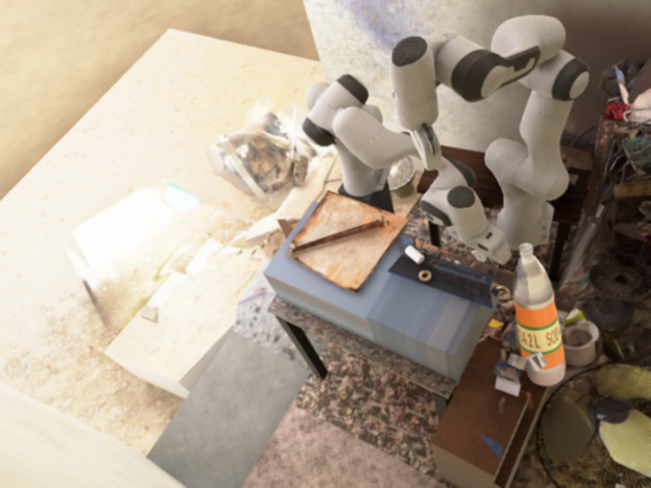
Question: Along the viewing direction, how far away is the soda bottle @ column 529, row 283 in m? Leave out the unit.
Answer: 1.47

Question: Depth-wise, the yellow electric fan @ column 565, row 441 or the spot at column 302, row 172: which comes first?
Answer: yellow electric fan @ column 565, row 441

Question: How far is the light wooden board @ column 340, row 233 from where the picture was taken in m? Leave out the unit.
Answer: 1.77

